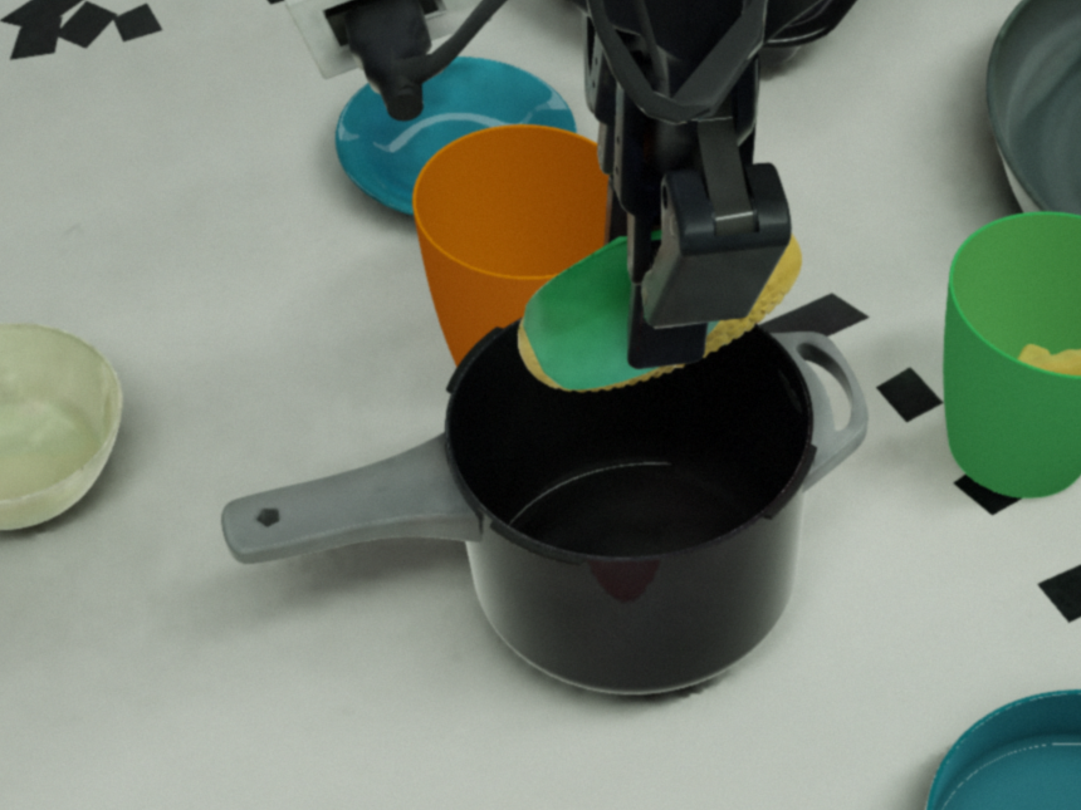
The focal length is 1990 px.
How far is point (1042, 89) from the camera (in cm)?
84.2
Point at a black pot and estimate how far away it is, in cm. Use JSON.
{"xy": [675, 584], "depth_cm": 58.8}
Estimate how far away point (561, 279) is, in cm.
57.0
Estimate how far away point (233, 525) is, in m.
0.605
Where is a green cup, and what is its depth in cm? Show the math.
Position in the image: (1006, 300)
Edge pixels: (1053, 212), (1053, 494)
Size in the image = 494 − 212 = 282 px
True size ≈ 9.8 cm
Depth = focal length × true size ÷ size in the image = 1990 × 9.8 ÷ 282 = 69.2 cm
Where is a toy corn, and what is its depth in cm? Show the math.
Position in the image: (563, 322)
Edge pixels: (562, 271), (614, 386)
Size in the image = √((614 − 562)² + (386 − 271)²) = 126 px
True size ≈ 3.6 cm
Depth = focal length × true size ÷ size in the image = 1990 × 3.6 ÷ 126 = 56.9 cm
